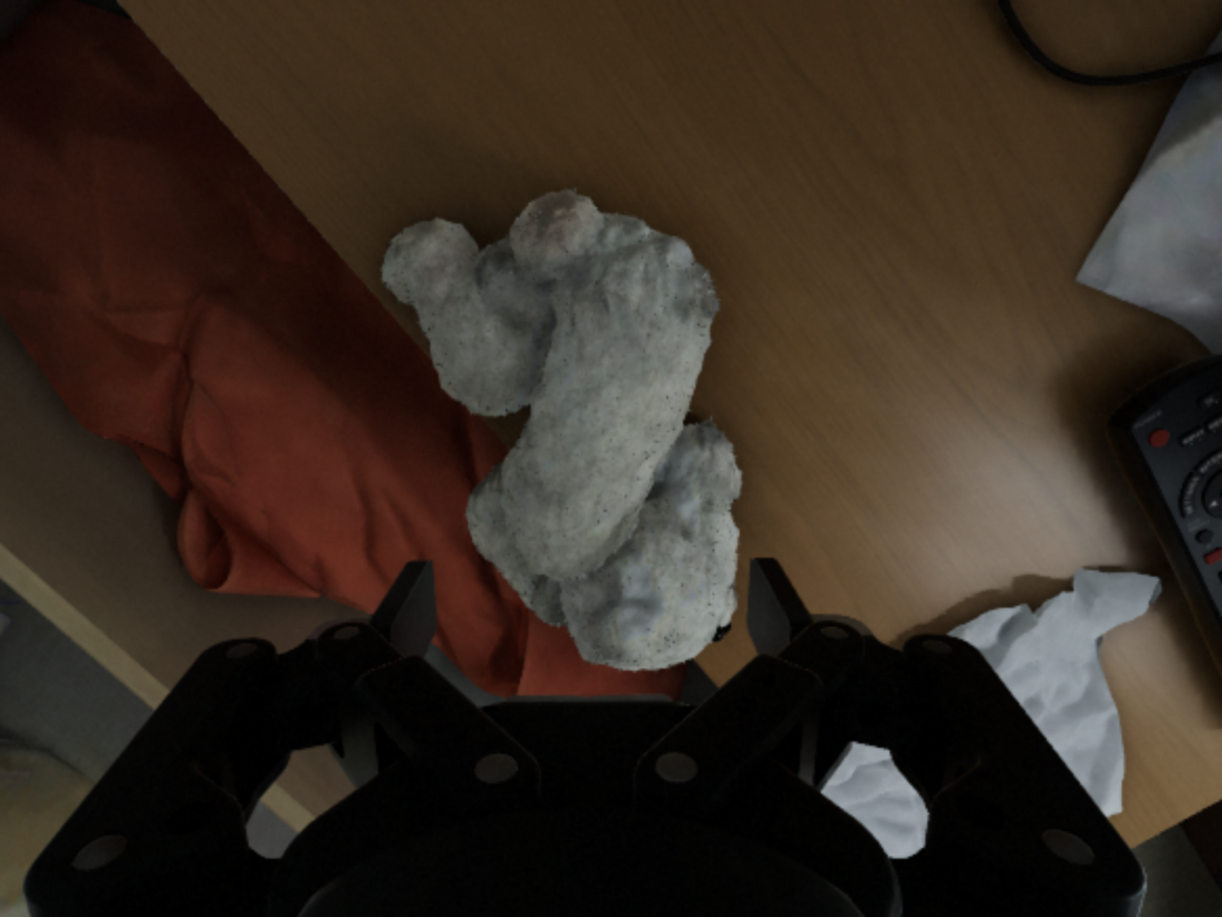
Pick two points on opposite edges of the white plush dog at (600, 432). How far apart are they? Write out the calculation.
Physical size ≈ 16.8 cm
Opposite edges: (522, 206), (679, 661)
Apparent size = √((679 - 522)² + (661 - 206)²) = 481 px
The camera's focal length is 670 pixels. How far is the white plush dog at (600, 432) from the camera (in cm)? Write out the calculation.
Distance = focal length · physical size / apparent size = 670 · 16.8 / 481 = 23.4 cm
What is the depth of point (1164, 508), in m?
0.277
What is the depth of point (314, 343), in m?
0.447
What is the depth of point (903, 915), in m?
0.087
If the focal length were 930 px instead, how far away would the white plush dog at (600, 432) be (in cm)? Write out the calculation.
Distance = focal length · physical size / apparent size = 930 · 16.8 / 481 = 32.5 cm
